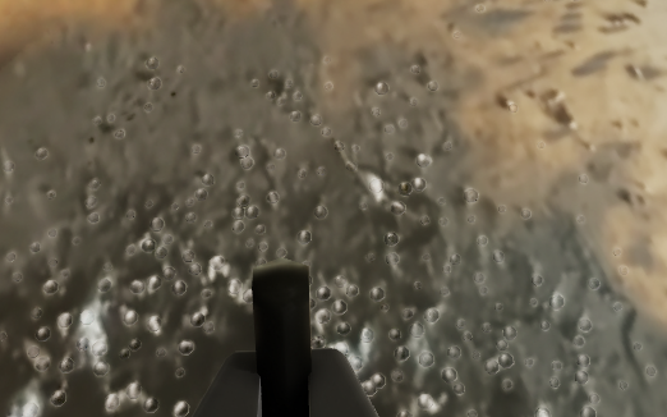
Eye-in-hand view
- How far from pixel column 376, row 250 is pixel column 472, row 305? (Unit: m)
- 0.02 m.
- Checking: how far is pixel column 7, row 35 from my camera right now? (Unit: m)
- 0.25 m.
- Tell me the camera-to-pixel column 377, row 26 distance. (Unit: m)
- 0.25 m.
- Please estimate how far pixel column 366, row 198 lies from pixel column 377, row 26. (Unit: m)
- 0.04 m.
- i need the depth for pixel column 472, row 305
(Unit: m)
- 0.22 m.
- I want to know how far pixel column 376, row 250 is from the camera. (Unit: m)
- 0.23 m.
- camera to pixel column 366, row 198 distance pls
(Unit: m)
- 0.23 m.
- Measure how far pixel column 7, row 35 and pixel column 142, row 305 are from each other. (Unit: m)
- 0.07 m.
